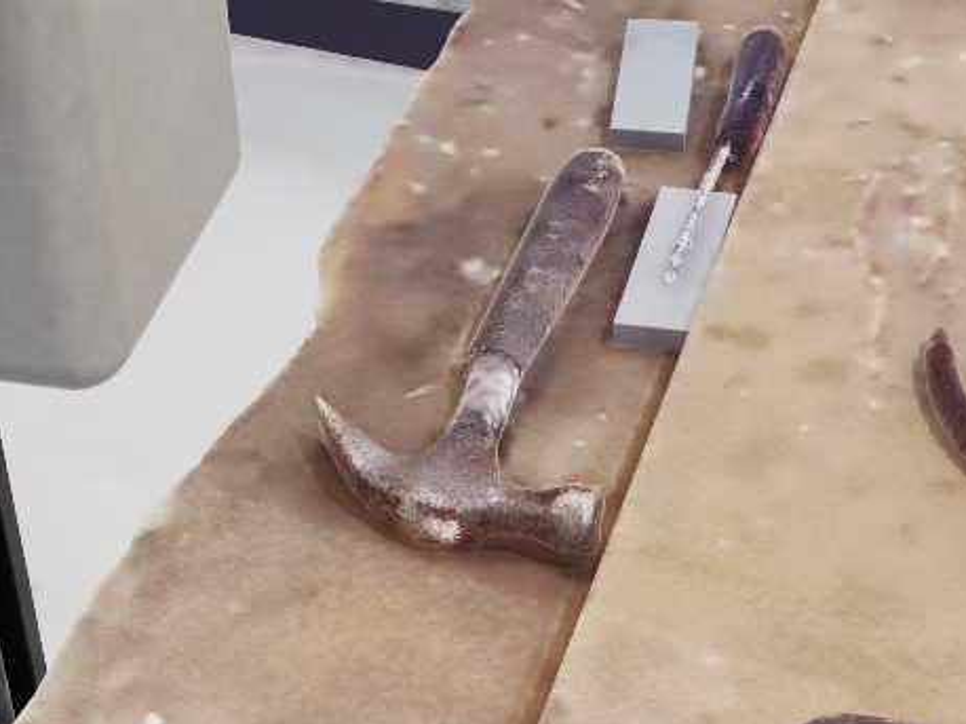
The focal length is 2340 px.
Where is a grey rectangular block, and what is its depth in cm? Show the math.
Position in the image: (642, 87)
Edges: (618, 79), (691, 89)
Apparent span = sqrt((691 - 618)**2 + (89 - 79)**2) = 74 px
Physical span ~ 3.6 cm
Distance from the camera = focal length * physical span / apparent span = 2340 * 3.6 / 74 = 113.8 cm
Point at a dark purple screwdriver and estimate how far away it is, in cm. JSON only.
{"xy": [739, 140], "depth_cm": 107.3}
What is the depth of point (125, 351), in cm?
83.2
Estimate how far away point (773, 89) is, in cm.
110.8
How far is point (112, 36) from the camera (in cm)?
77.9
